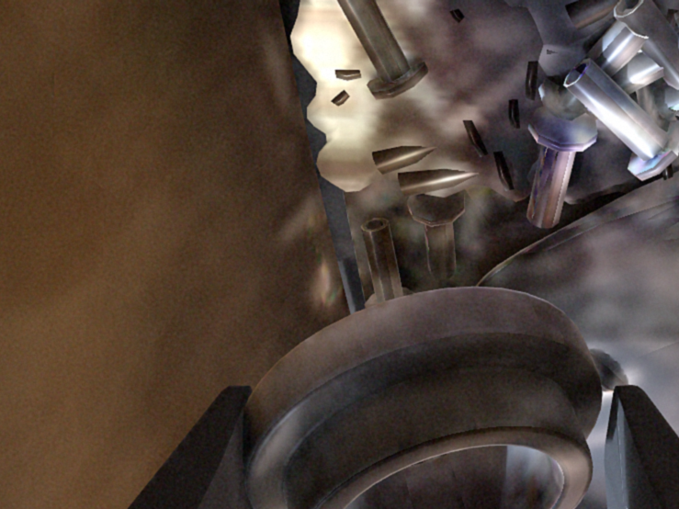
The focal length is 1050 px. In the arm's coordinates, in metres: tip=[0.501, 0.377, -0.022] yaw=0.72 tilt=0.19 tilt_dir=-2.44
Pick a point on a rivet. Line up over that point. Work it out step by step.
Rivet: pixel (391, 290)
Going straight down, the gripper lands at: (519, 95)
Gap right in the image ≈ -0.027 m
Gap up in the image ≈ -0.056 m
Image right, in the arm's axes = (cos(yaw), sin(yaw)) = (cos(0.72), sin(0.72)) = (0.752, 0.659)
Image up, in the arm's axes = (-sin(yaw), cos(yaw)) = (-0.659, 0.752)
Move = gap right × image right + gap up × image up = -0.027 × (0.752, 0.659) + (-0.056) × (-0.659, 0.752) = (0.017, -0.060) m
Goal = tip + move = (0.501, 0.377) + (0.017, -0.060) = (0.518, 0.317) m
Length of the move = √(0.017² + (-0.060)²) = 0.062 m
Already lined up (within 0.02 m)? 0.062 ≥ 0.02, so no
